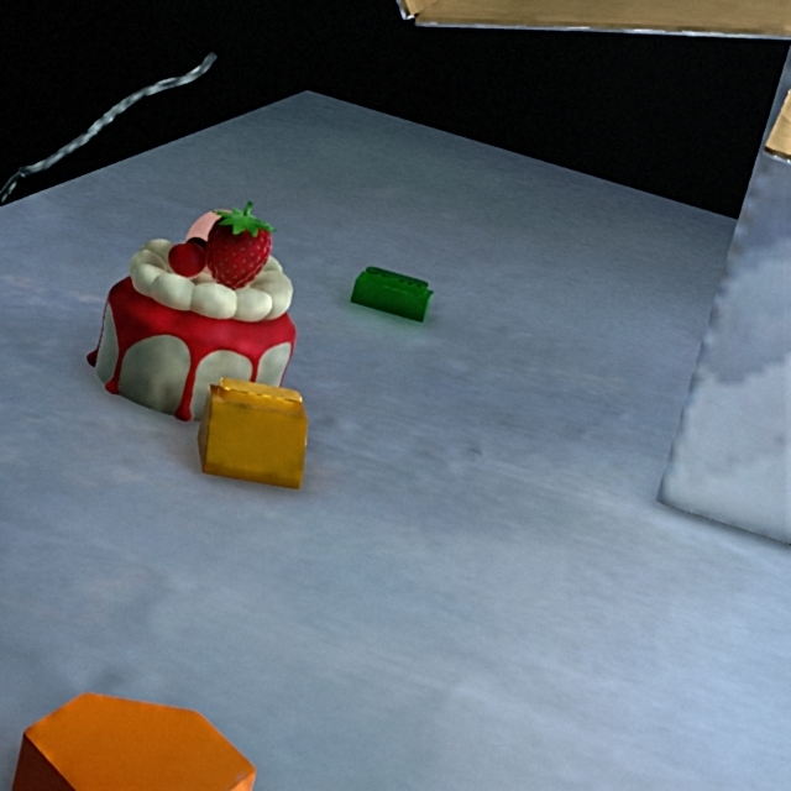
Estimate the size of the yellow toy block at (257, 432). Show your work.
True span ≈ 3.6 cm
Edges: (200, 423), (306, 441)
Span in pixels = √((306 − 200)² + (441 − 423)²) = 108 px
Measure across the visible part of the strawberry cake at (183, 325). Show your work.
True span ≈ 7.5 cm
Edges: (90, 365), (290, 280)
Span in pixels = √((290 − 90)² + (365 − 280)²) = 217 px
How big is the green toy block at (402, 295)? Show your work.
True span ≈ 3.3 cm
Edges: (354, 282), (431, 303)
Span in pixels = √((431 − 354)² + (303 − 282)²) = 80 px
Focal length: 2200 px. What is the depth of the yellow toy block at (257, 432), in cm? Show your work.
Depth = focal length × true span ÷ span in pixels = 2200 × 3.6 ÷ 108 = 73.3 cm
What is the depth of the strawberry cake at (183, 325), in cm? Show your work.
Depth = focal length × true span ÷ span in pixels = 2200 × 7.5 ÷ 217 = 76.0 cm
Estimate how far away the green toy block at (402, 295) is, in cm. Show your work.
Depth = focal length × true span ÷ span in pixels = 2200 × 3.3 ÷ 80 = 90.8 cm
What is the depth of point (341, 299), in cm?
91.5
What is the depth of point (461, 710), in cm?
58.1
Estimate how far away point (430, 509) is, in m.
0.71
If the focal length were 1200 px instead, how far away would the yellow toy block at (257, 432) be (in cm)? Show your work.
Depth = focal length × true span ÷ span in pixels = 1200 × 3.6 ÷ 108 = 40.0 cm
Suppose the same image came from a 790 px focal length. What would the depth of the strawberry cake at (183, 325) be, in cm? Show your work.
Depth = focal length × true span ÷ span in pixels = 790 × 7.5 ÷ 217 = 27.3 cm
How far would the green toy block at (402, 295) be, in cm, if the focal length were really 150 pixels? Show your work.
Depth = focal length × true span ÷ span in pixels = 150 × 3.3 ÷ 80 = 6.2 cm
